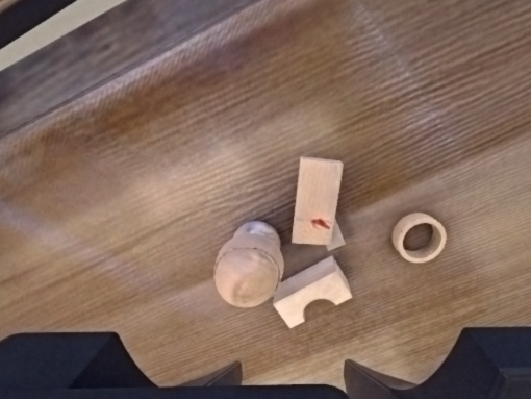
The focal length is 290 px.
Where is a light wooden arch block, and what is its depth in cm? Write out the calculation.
Pixel: (293, 302)
Edges: (276, 311), (344, 275)
Span in the image = sqrt((344 - 276)^2 + (311 - 275)^2) = 77 px
Real span ≈ 6.5 cm
Distance = focal length * real span / span in the image = 290 * 6.5 / 77 = 24.5 cm
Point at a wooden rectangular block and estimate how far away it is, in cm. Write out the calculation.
Pixel: (307, 216)
Edges: (313, 243), (322, 158)
Span in the image = sqrt((322 - 313)^2 + (243 - 158)^2) = 85 px
Real span ≈ 6.1 cm
Distance = focal length * real span / span in the image = 290 * 6.1 / 85 = 20.8 cm
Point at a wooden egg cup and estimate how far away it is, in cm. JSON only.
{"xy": [252, 230], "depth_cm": 24.0}
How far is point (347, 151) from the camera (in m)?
0.23
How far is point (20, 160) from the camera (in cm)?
22.7
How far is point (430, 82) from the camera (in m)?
0.22
